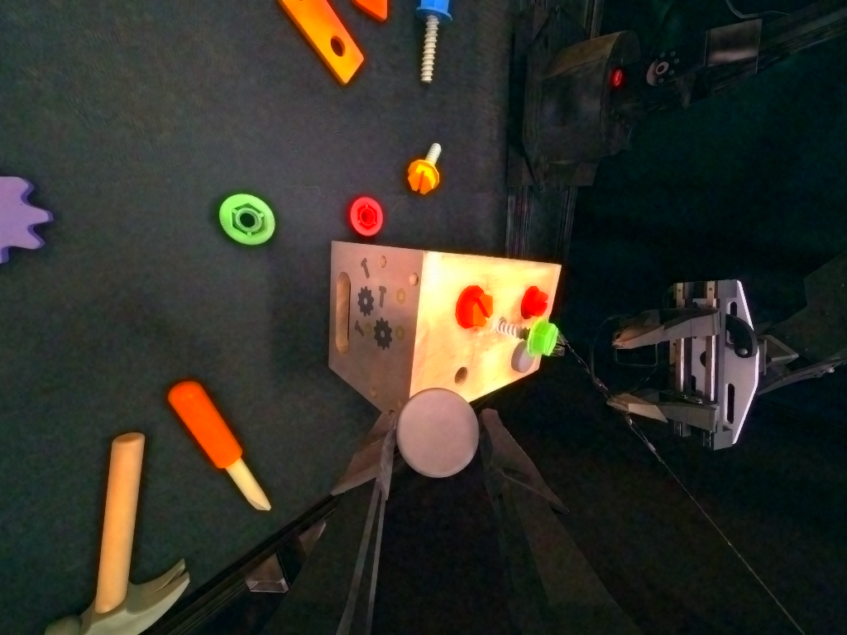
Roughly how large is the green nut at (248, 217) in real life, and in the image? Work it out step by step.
Physical size ≈ 3.4 cm
Edges: (230, 236), (263, 202)
Size in pixels = √((263 - 230)² + (236 - 202)²) = 47 px
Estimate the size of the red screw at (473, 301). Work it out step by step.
Physical size ≈ 3.1 cm
Edges: (473, 285), (473, 326)
Size in pixels = 326 - 285 = 41 px
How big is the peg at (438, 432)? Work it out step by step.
Physical size ≈ 3.2 cm
Edges: (395, 432), (478, 432)
Size in pixels = 478 - 395 = 83 px
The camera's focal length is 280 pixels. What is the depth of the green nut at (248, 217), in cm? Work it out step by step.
Depth = focal length × physical size / size in pixels = 280 × 3.4 / 47 = 20.3 cm
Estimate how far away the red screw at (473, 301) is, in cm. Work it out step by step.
Depth = focal length × physical size / size in pixels = 280 × 3.1 / 41 = 21.2 cm
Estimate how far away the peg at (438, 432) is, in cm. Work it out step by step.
Depth = focal length × physical size / size in pixels = 280 × 3.2 / 83 = 10.8 cm
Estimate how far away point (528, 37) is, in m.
0.322
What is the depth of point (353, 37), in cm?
22.6
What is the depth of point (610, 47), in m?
0.300
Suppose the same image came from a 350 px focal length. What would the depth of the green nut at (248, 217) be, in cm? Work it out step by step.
Depth = focal length × physical size / size in pixels = 350 × 3.4 / 47 = 25.3 cm
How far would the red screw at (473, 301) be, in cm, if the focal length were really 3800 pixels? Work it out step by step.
Depth = focal length × physical size / size in pixels = 3800 × 3.1 / 41 = 287.3 cm
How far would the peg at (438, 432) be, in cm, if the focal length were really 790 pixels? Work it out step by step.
Depth = focal length × physical size / size in pixels = 790 × 3.2 / 83 = 30.5 cm
